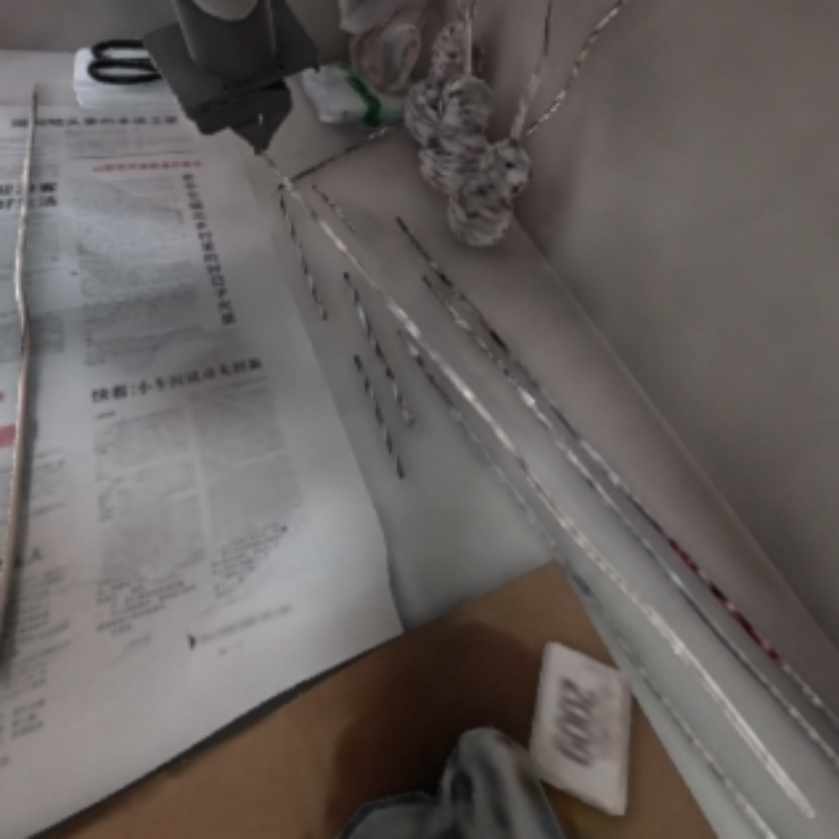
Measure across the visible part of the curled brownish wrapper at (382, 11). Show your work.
True size ≈ 9.5 cm
Edge pixels: (339, 0), (423, 22)
Apparent size = √((423 - 339)² + (22 - 0)²) = 87 px
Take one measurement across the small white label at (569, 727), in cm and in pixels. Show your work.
True size ≈ 4.9 cm
Edge pixels: (532, 726), (629, 731)
Apparent size = √((629 - 532)² + (731 - 726)²) = 97 px
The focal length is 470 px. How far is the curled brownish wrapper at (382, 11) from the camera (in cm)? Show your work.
Depth = focal length · true size / apparent size = 470 · 9.5 / 87 = 51.3 cm
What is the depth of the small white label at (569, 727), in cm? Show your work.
Depth = focal length · true size / apparent size = 470 · 4.9 / 97 = 23.7 cm
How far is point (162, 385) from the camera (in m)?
0.317
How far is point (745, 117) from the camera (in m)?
0.275
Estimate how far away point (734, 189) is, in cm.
28.9
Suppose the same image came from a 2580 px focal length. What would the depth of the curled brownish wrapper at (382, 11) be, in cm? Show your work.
Depth = focal length · true size / apparent size = 2580 · 9.5 / 87 = 281.7 cm
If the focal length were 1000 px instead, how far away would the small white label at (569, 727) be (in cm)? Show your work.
Depth = focal length · true size / apparent size = 1000 · 4.9 / 97 = 50.5 cm
